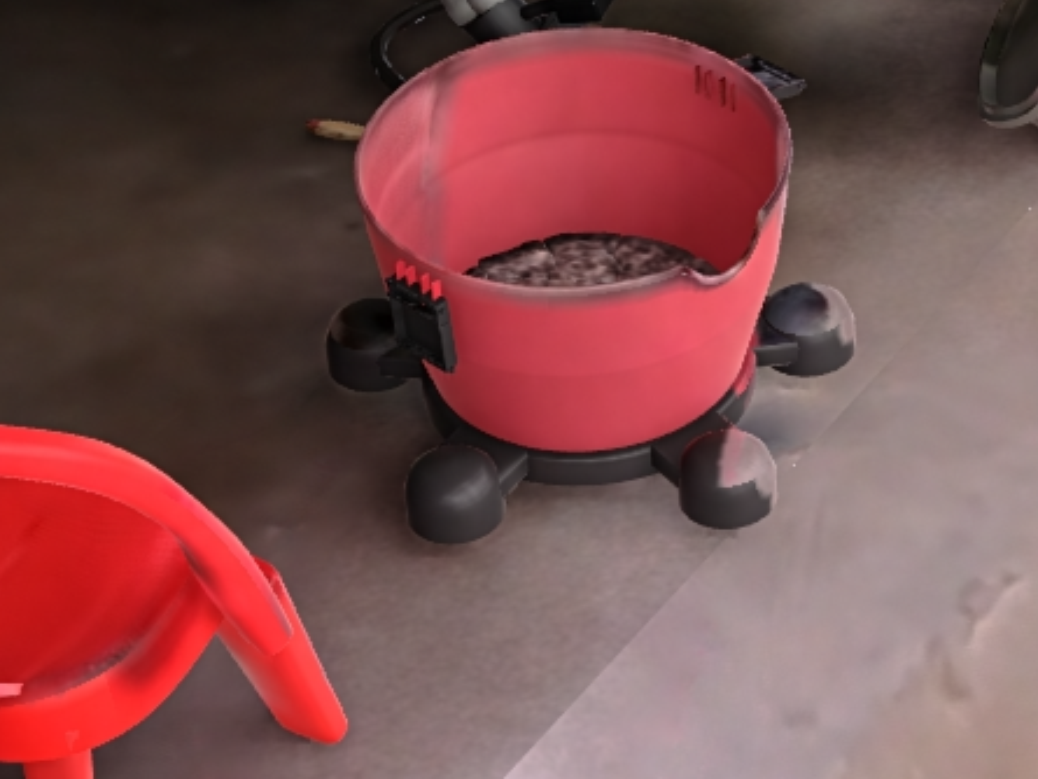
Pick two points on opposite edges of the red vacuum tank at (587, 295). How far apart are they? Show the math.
Actual size ~ 38.9 cm
Edge pixels: (574, 28), (597, 484)
Apparent size = sqrt((597 - 574)**2 + (484 - 28)**2) = 457 px
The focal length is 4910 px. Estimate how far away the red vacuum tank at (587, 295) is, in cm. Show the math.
Depth = focal length * actual size / apparent size = 4910 * 38.9 / 457 = 417.9 cm
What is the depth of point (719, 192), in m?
4.06
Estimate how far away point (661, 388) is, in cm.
387.4
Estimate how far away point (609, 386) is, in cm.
384.9
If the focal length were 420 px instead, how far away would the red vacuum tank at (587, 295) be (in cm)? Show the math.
Depth = focal length * actual size / apparent size = 420 * 38.9 / 457 = 35.8 cm
